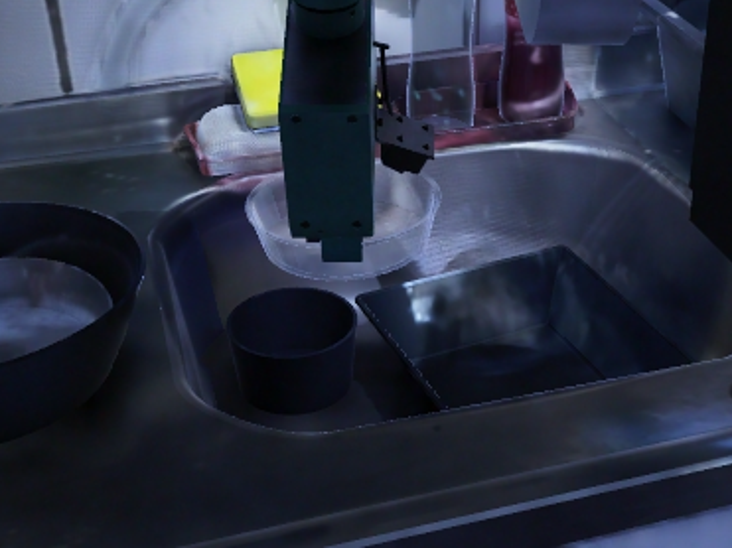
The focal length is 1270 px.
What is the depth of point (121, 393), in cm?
75.6
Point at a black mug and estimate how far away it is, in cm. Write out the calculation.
Location: (289, 353)
Endpoints: (230, 351), (355, 351)
Size in the image = 355 - 230 = 125 px
Real size ~ 9.1 cm
Distance from the camera = focal length * real size / size in the image = 1270 * 9.1 / 125 = 92.5 cm
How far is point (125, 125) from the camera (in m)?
1.04
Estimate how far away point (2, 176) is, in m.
1.00
